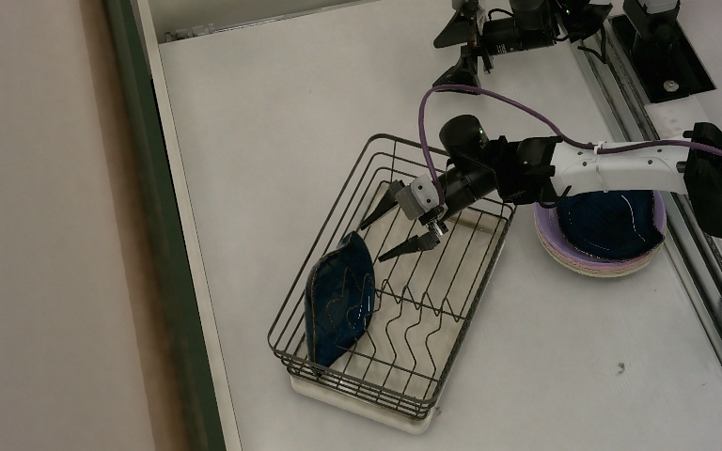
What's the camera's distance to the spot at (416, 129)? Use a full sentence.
The camera sees the spot at (416, 129) at a depth of 2.12 metres.
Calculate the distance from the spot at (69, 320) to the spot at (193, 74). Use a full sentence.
In the real scene, the spot at (69, 320) and the spot at (193, 74) are separated by 1.43 metres, point to point.
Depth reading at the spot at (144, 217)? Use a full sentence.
The distance between the camera and the spot at (144, 217) comes out to 2.08 metres.
